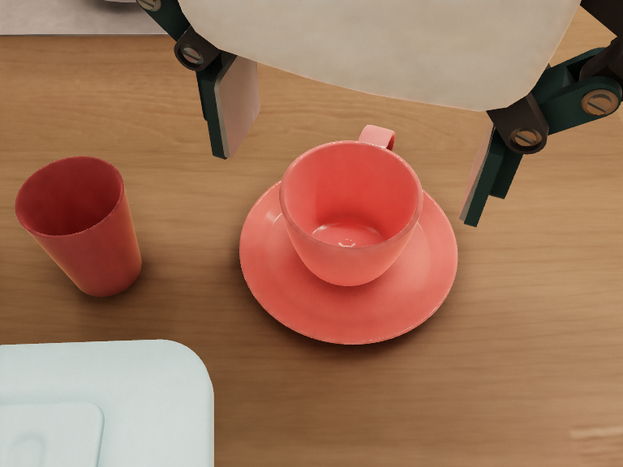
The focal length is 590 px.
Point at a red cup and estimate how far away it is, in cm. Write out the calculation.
Pixel: (65, 212)
Edges: (42, 167), (138, 273)
Apparent size = sqrt((138 - 42)**2 + (273 - 167)**2) = 143 px
Real size ~ 6.1 cm
Depth = focal length * real size / apparent size = 590 * 6.1 / 143 = 25.2 cm
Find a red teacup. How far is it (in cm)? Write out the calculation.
Pixel: (372, 194)
Edges: (322, 144), (385, 271)
Apparent size = sqrt((385 - 322)**2 + (271 - 144)**2) = 142 px
Real size ~ 6.1 cm
Depth = focal length * real size / apparent size = 590 * 6.1 / 142 = 25.3 cm
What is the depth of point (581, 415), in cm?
23.5
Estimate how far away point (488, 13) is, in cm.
13.2
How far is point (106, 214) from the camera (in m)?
0.267
